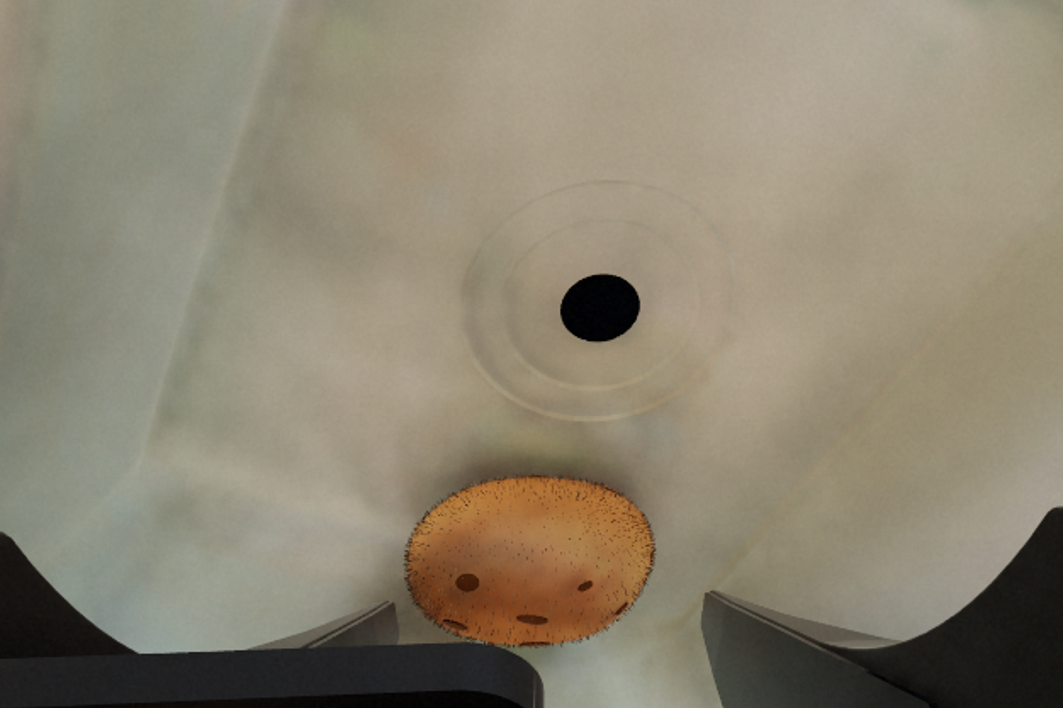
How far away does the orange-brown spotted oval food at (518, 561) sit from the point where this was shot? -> 134 mm.
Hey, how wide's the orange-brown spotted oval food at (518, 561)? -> 58 mm.
